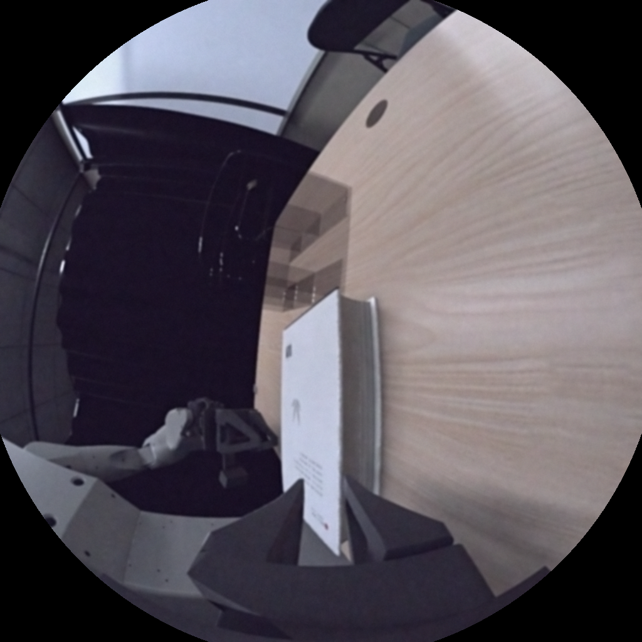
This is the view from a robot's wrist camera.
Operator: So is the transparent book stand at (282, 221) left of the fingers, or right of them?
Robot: left
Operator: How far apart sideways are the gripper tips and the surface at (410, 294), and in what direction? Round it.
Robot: right: 6 cm
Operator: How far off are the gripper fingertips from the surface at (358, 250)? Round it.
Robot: about 20 cm
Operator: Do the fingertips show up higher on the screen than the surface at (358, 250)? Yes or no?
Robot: no
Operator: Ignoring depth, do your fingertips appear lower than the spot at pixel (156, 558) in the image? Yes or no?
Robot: no
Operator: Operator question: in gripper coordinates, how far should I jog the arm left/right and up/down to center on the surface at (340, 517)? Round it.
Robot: right: 1 cm and down: 5 cm
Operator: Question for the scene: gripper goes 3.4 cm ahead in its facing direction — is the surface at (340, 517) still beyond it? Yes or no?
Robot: no
